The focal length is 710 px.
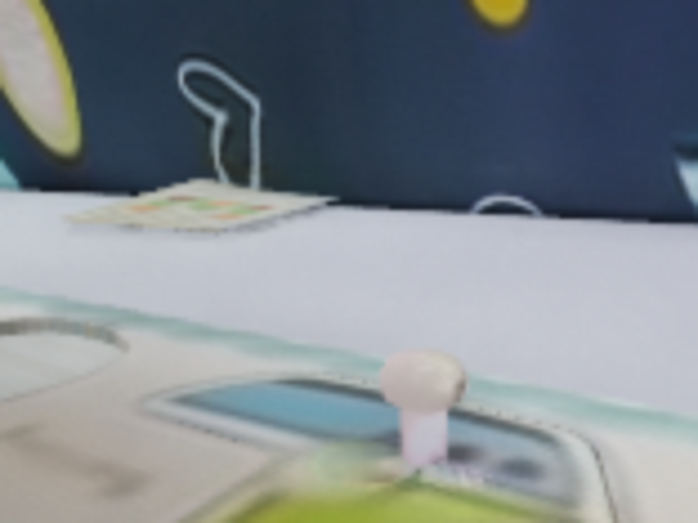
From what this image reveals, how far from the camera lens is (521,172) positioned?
0.295 m

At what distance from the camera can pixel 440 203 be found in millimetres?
322

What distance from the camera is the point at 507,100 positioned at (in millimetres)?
281

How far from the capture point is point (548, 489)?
70 millimetres

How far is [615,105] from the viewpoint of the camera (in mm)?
264

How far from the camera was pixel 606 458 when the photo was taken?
76 millimetres

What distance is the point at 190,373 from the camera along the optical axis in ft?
0.353

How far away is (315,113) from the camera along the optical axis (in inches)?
12.78

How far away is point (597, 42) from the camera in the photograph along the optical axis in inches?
10.33
